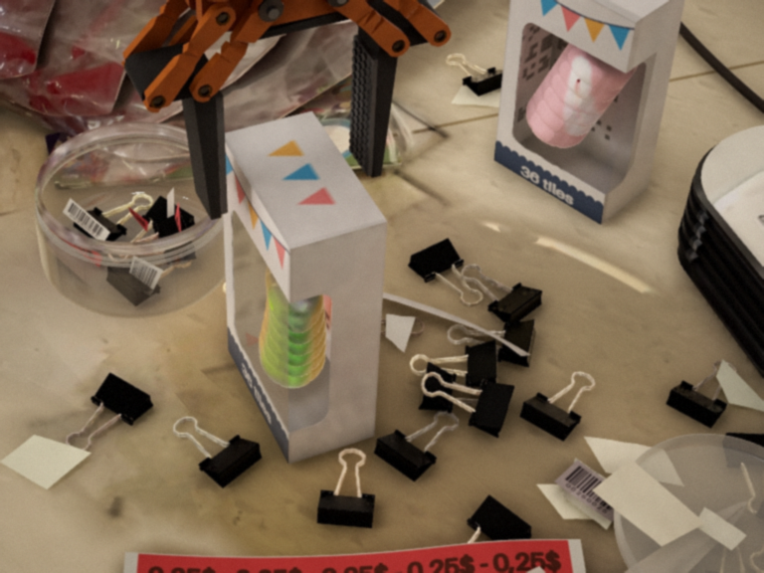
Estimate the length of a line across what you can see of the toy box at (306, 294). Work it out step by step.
Actual size ~ 16.0 cm
Opposite edges: (300, 113), (313, 455)
Apparent size = sqrt((313 - 300)**2 + (455 - 113)**2) = 342 px
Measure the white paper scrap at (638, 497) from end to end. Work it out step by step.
Actual size ~ 4.0 cm
Opposite edges: (611, 474), (682, 535)
Apparent size = sqrt((682 - 611)**2 + (535 - 474)**2) = 94 px
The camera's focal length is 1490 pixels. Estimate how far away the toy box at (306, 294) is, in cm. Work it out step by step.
Distance from the camera = focal length * actual size / apparent size = 1490 * 16.0 / 342 = 69.7 cm
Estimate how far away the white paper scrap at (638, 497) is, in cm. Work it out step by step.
Distance from the camera = focal length * actual size / apparent size = 1490 * 4.0 / 94 = 63.4 cm
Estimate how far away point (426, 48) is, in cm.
94.4
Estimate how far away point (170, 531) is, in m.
0.667
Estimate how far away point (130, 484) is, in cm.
68.5
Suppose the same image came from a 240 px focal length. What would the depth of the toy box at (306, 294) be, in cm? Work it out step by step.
Distance from the camera = focal length * actual size / apparent size = 240 * 16.0 / 342 = 11.2 cm
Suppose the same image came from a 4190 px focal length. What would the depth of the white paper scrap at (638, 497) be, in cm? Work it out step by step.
Distance from the camera = focal length * actual size / apparent size = 4190 * 4.0 / 94 = 178.3 cm
